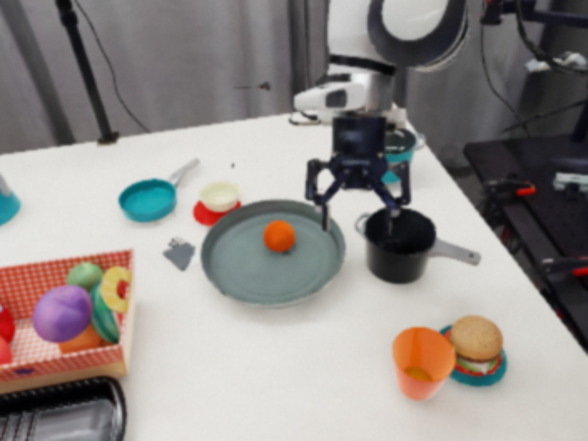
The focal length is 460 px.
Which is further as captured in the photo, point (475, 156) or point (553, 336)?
point (475, 156)

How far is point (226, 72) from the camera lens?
1635 millimetres

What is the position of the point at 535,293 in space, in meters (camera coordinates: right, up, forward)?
(0.389, -0.116, 0.750)

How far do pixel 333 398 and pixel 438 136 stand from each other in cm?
164.5

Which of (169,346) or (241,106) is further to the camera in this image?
(241,106)

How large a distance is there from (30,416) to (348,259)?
0.53 meters

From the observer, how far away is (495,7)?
36.74 inches

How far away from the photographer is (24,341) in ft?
2.37

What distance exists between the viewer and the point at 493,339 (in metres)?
0.62

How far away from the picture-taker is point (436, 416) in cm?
61.4

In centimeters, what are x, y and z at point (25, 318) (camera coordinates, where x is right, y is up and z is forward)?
(-43.4, -15.7, 75.5)

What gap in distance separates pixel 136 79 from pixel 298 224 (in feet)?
3.38

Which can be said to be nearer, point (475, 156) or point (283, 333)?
point (283, 333)

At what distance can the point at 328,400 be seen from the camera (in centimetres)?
63.7

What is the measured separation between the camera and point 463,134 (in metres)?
2.02

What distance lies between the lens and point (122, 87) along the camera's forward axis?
5.242 ft

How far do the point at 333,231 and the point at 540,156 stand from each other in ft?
1.75
